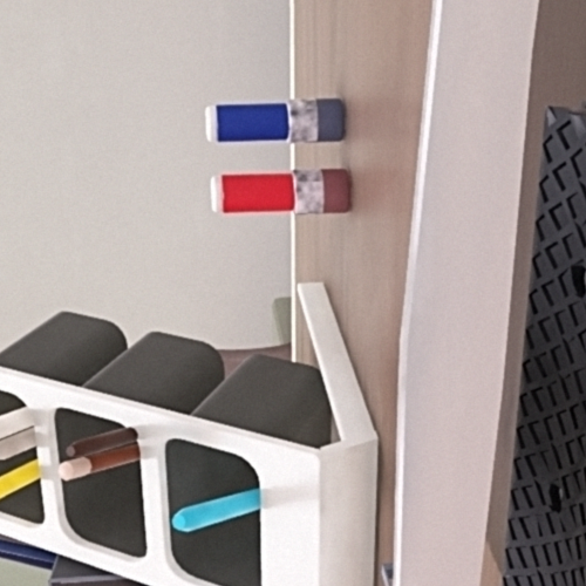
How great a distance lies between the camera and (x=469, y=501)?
0.17 m

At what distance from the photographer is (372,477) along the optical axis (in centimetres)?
44.4

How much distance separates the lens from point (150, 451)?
1.540 ft

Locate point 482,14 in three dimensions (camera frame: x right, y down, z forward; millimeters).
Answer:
(19, -29, 101)

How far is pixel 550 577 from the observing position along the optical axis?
8.0 centimetres

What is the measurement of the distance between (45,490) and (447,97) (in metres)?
0.47

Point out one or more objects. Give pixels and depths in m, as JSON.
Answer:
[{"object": "red cylinder", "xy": [311, 190], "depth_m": 0.467}, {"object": "light blue pencil", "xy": [224, 510], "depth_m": 0.414}]

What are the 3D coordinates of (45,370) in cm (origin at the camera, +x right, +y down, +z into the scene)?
(-12.7, 4.0, 51.9)

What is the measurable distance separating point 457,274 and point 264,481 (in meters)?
0.34

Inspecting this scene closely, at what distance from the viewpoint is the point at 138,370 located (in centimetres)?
51.6

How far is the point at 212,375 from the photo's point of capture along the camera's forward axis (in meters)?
0.53

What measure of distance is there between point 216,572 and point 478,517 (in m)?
0.33

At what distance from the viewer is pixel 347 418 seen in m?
0.45

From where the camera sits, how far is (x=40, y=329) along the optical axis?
56.2 centimetres
